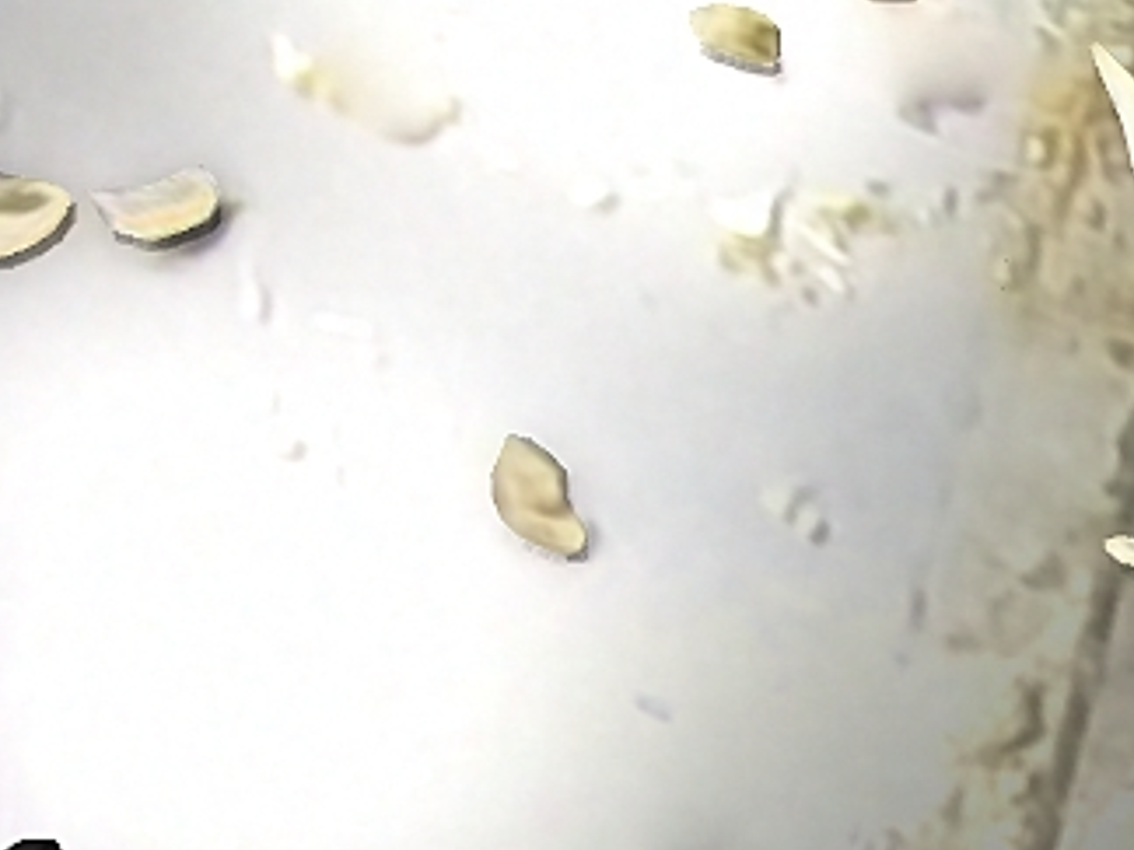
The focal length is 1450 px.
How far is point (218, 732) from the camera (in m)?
0.244
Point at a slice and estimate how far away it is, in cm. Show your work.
Position in the image: (169, 201)
Edge pixels: (101, 219), (219, 193)
Size in the image = √((219 - 101)² + (219 - 193)²) = 121 px
Physical size ≈ 2.2 cm
Distance from the camera = focal length · physical size / size in the image = 1450 · 2.2 / 121 = 26.4 cm
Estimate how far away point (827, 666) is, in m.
0.247
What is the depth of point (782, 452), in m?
0.256
